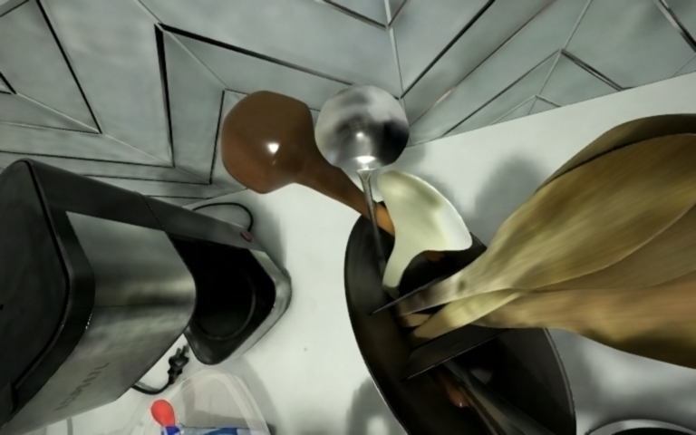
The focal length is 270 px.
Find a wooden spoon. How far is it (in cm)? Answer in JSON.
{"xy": [623, 181], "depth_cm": 9.3}
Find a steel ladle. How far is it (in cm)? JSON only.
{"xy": [361, 130], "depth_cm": 18.9}
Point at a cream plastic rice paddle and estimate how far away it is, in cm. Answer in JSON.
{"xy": [415, 218], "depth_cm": 23.3}
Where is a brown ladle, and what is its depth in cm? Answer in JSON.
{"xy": [261, 140], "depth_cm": 18.2}
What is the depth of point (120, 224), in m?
0.215
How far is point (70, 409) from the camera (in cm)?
18.8
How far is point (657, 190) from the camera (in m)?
0.085
